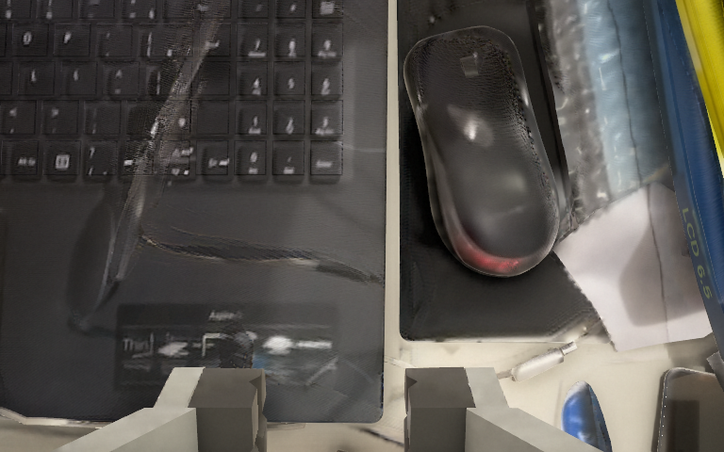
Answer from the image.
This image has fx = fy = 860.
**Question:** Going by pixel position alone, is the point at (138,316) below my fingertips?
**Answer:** no

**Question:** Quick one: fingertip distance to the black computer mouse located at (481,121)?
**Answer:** ~24.2 centimetres

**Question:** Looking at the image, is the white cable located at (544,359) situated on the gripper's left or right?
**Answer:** right

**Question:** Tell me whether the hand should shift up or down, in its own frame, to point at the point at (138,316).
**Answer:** down

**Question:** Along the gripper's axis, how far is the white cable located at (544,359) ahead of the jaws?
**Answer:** ~21.6 centimetres

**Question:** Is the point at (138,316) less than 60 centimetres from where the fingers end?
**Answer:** yes

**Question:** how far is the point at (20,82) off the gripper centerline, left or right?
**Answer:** left 14.9 centimetres

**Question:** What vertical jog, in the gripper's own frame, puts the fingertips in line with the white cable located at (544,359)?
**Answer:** down 8.7 centimetres

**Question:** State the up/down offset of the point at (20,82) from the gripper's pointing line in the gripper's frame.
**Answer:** up 2.9 centimetres

